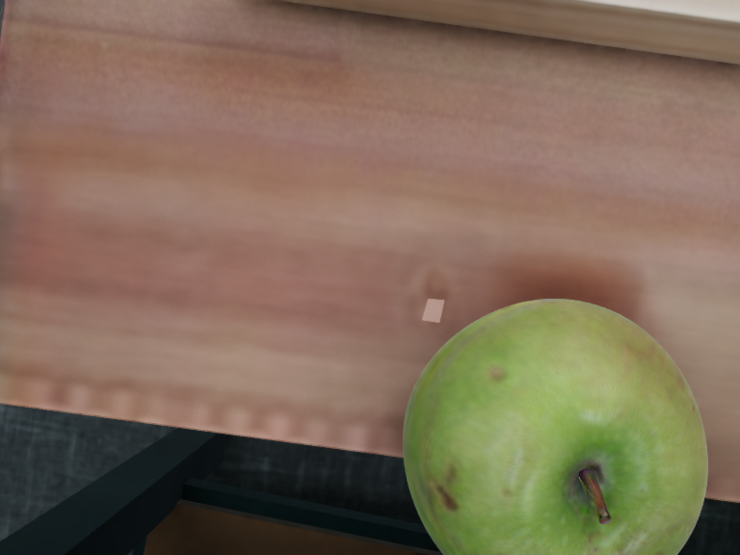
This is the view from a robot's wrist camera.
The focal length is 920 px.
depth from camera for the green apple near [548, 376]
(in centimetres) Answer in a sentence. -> The estimated depth of the green apple near [548, 376] from the camera is 19.0cm.
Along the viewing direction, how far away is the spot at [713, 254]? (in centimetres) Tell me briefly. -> The spot at [713, 254] appears at a camera distance of 24.9cm.
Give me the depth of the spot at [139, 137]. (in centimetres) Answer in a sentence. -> Along the camera's viewing axis, the spot at [139, 137] is 25.6cm out.
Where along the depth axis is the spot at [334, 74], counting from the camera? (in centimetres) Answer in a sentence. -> The range from the camera to the spot at [334, 74] is 25.4cm.
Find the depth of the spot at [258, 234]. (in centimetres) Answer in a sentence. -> From the viewpoint of this photo, the spot at [258, 234] is 25.5cm away.
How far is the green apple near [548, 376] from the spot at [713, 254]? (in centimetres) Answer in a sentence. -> As the crow flies, the green apple near [548, 376] to the spot at [713, 254] is 8.6cm.
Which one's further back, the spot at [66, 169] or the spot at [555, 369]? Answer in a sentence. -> Checking the spot at [66, 169] against the spot at [555, 369], the farther from the camera turns out to be the spot at [66, 169].
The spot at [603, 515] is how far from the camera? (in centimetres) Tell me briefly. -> The depth of the spot at [603, 515] is 18.4cm.
